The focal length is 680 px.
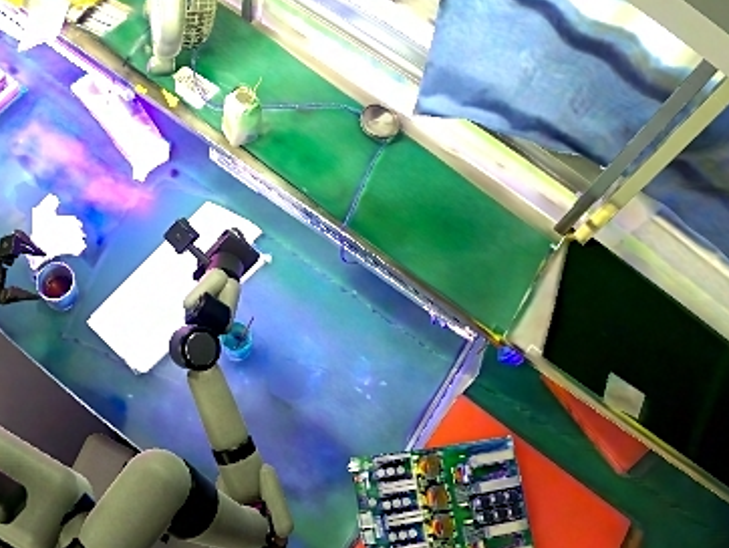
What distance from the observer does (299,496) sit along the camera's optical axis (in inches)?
50.19

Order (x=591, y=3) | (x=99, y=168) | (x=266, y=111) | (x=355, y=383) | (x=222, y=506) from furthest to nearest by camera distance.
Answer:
(x=99, y=168)
(x=355, y=383)
(x=266, y=111)
(x=591, y=3)
(x=222, y=506)

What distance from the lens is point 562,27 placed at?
39.99 inches

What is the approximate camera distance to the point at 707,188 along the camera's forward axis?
1.096 m

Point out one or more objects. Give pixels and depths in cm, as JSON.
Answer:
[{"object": "circuit board", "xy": [438, 526], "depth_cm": 123.1}]

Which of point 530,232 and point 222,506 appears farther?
point 530,232

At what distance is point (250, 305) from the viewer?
141.7cm

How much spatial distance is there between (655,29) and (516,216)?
0.466m

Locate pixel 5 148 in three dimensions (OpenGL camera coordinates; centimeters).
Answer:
(-86.2, 30.1, -145.5)

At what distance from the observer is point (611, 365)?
118.5 centimetres

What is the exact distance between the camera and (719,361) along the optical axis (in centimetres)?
123.5

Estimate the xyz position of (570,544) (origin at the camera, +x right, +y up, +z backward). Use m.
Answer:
(0.424, -0.570, -1.299)

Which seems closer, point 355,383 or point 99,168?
point 355,383

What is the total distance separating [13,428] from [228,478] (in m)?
1.314

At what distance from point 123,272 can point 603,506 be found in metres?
1.145

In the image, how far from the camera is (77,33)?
1267 millimetres

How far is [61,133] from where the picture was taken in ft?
4.910

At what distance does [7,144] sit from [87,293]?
0.453 m
